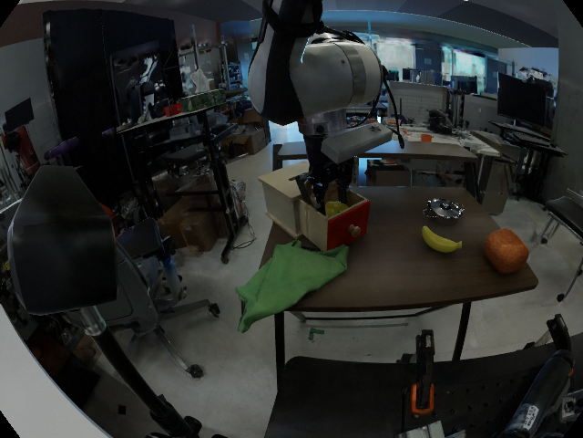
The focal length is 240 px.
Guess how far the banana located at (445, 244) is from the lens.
Approx. 43.2 cm
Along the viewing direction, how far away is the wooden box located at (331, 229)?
Approx. 44.0 cm
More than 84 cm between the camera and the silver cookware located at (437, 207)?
No
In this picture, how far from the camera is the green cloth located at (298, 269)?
Approx. 43.5 cm
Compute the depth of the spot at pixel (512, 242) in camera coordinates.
Approx. 34.6 cm
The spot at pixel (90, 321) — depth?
Approx. 10.4 cm
